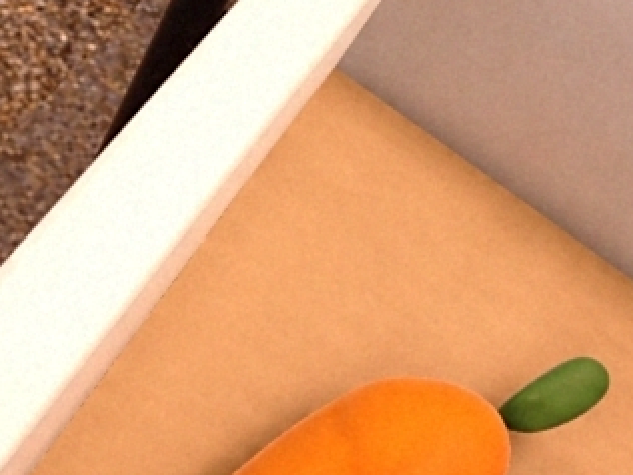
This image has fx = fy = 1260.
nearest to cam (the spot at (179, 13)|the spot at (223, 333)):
spot at (223, 333)
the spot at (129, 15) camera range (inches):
31.6
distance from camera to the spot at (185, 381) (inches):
8.3
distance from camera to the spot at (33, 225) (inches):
28.1
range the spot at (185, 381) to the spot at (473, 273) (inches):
2.4
